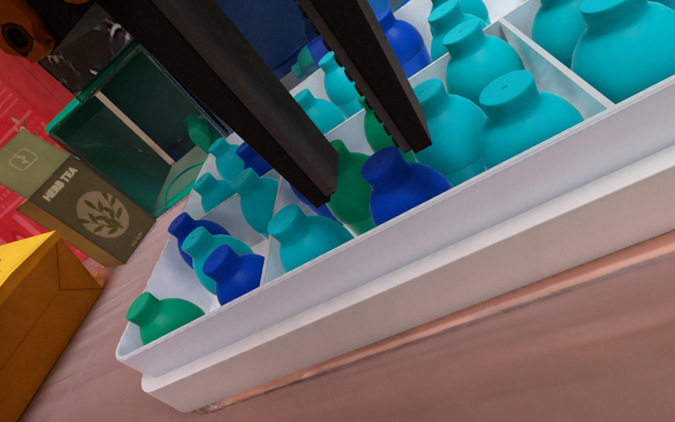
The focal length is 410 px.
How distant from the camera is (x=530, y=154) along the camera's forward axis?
0.309 ft

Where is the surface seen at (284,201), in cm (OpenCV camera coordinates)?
(-2.2, -0.4, 17.0)

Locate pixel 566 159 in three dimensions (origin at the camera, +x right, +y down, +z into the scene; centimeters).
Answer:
(5.1, -1.1, 9.5)

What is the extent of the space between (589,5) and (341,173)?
0.08 metres

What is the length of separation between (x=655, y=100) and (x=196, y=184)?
190 mm

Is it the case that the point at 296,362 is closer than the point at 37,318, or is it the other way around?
the point at 296,362

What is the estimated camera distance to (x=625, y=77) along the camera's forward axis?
105mm

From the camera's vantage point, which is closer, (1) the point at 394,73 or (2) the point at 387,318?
(1) the point at 394,73

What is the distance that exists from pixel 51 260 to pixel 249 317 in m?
0.25

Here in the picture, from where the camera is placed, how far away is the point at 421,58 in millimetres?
219

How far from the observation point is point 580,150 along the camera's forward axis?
0.09m

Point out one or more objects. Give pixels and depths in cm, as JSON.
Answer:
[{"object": "olive box", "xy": [64, 192], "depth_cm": 32.3}]

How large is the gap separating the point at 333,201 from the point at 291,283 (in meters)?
0.04

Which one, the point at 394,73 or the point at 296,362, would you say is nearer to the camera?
the point at 394,73

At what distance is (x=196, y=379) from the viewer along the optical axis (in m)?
0.14

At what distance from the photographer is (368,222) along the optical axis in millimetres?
145

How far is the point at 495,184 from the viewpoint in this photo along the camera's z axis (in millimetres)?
99

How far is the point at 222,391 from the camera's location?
0.15 metres
